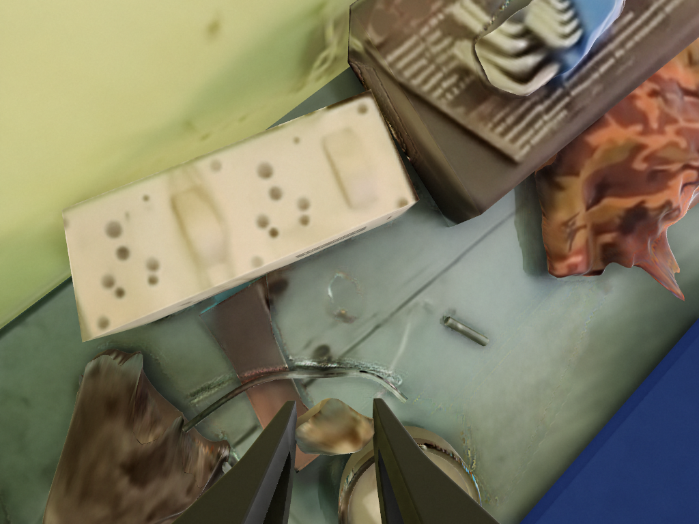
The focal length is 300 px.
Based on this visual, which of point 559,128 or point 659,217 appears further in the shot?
point 659,217

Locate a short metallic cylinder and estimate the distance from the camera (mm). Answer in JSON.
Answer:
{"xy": [460, 328], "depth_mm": 217}

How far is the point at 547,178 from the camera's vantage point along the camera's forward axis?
20.9 centimetres

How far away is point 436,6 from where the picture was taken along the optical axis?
0.594ft

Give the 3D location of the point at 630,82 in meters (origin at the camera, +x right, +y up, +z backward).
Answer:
(0.172, 0.110, -0.183)

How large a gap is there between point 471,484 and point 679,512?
0.337ft

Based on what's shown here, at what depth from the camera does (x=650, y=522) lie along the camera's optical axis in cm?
16.4

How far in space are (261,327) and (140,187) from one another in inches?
4.50

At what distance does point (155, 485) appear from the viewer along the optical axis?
0.174 metres

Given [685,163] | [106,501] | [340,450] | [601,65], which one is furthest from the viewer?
[685,163]

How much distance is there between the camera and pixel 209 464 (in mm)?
198

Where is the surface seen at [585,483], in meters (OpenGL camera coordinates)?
(0.159, -0.149, -0.201)

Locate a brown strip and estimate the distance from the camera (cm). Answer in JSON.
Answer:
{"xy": [235, 327], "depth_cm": 21.6}

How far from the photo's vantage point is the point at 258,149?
0.170 m

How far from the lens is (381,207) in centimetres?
17.2

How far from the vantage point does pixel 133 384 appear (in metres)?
0.195

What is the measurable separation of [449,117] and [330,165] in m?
0.078

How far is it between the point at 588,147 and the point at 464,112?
0.092m

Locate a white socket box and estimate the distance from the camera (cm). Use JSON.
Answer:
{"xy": [117, 253], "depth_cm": 16.6}

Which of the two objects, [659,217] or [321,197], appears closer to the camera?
[321,197]
